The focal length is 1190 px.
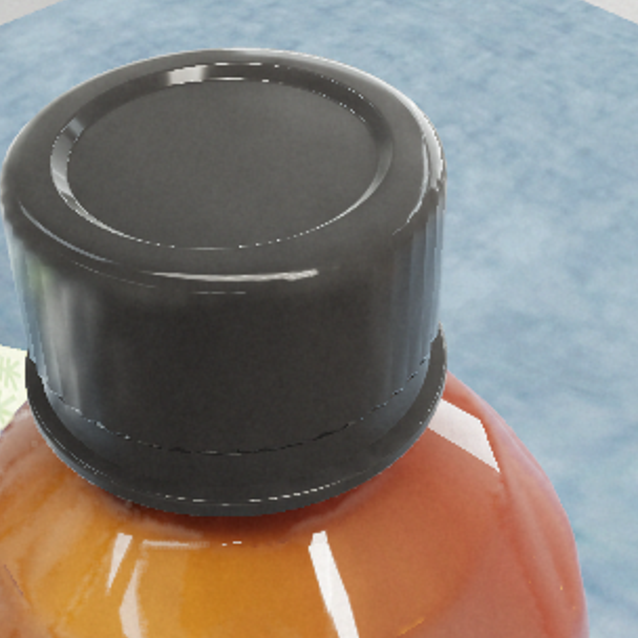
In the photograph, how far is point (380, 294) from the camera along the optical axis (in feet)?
0.247

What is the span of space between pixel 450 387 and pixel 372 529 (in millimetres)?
20

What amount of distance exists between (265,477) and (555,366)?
14.75 inches

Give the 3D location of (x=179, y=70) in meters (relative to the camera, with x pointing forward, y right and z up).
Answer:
(0.089, -0.010, 0.019)

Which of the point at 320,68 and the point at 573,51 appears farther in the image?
the point at 573,51

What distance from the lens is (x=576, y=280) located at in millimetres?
480

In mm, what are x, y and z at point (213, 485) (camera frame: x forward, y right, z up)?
(81, -7, -11)

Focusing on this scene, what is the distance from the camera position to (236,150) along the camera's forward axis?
0.082 m

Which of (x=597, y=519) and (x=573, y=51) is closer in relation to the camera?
(x=597, y=519)

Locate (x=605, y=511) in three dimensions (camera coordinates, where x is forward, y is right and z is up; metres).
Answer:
(0.396, 0.095, -0.064)

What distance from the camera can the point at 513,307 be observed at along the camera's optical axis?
18.34 inches

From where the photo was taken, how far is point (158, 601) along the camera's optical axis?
0.282 feet

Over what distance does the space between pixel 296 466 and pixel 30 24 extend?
21.93 inches

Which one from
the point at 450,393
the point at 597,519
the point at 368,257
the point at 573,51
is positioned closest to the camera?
the point at 368,257

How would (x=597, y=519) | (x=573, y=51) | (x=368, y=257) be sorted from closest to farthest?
(x=368, y=257), (x=597, y=519), (x=573, y=51)

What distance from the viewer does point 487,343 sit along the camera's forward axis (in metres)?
0.451

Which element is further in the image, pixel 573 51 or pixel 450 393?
pixel 573 51

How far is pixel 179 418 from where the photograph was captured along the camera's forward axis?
0.077 m

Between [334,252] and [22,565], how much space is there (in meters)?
0.039

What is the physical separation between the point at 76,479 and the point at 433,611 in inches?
1.14

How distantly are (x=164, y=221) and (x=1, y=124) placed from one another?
48.2 cm

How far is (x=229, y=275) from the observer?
7.0 cm

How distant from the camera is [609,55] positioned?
606 mm
